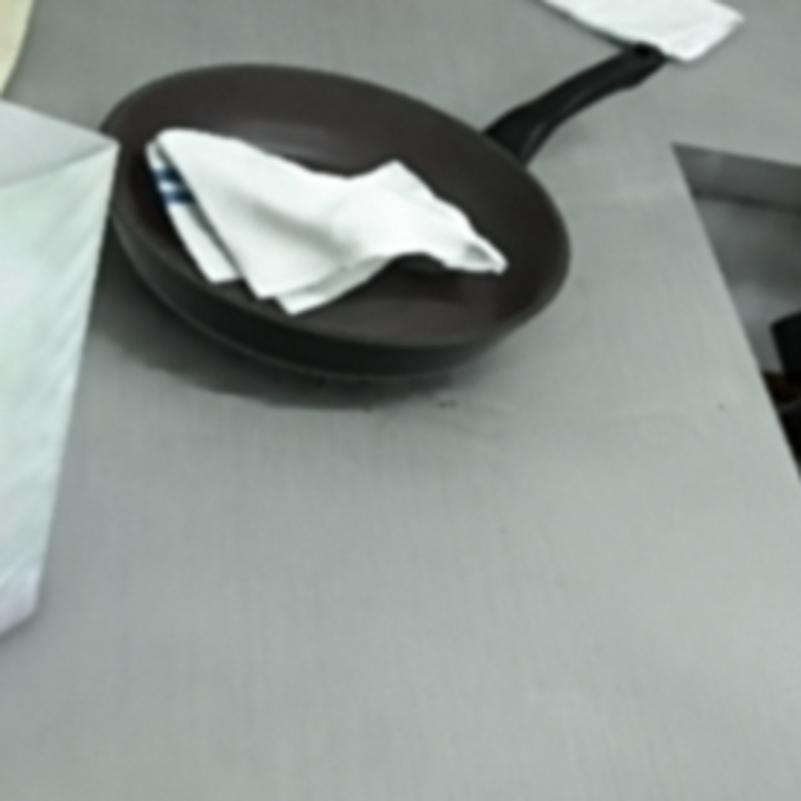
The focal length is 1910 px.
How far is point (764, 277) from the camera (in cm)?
169.0
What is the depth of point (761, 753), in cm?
103.9
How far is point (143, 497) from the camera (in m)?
1.056
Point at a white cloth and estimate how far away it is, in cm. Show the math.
Pixel: (277, 204)
Edge pixels: (168, 210), (504, 263)
Apparent span = √((504 - 168)² + (263 - 210)²) = 340 px
Physical span ≈ 22.1 cm
Distance = focal length · physical span / apparent span = 1910 · 22.1 / 340 = 124.2 cm
